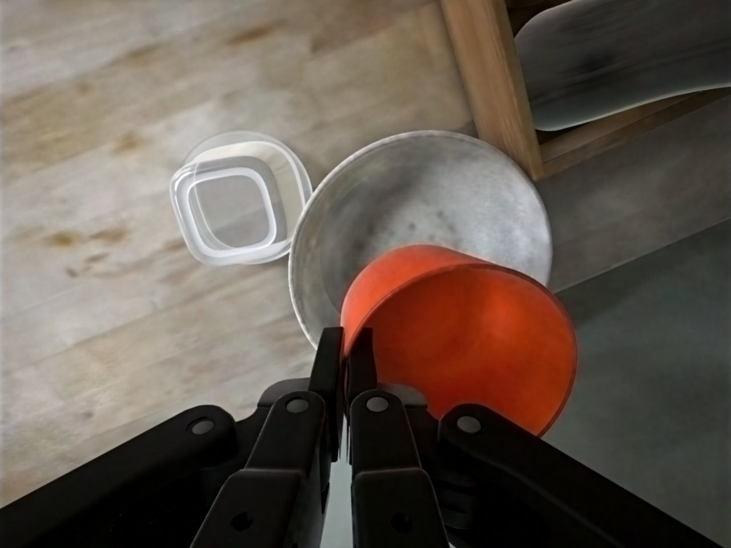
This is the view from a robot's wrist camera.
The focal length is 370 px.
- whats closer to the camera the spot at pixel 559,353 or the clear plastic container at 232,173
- the spot at pixel 559,353
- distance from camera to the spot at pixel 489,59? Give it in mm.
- 183 mm
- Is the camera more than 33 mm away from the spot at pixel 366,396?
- yes
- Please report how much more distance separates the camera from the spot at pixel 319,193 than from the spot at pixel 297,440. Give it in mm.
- 110 mm
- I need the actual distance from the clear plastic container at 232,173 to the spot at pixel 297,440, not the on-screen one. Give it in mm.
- 129 mm
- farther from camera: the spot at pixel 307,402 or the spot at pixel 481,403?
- the spot at pixel 481,403
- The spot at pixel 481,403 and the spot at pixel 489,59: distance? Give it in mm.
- 160 mm
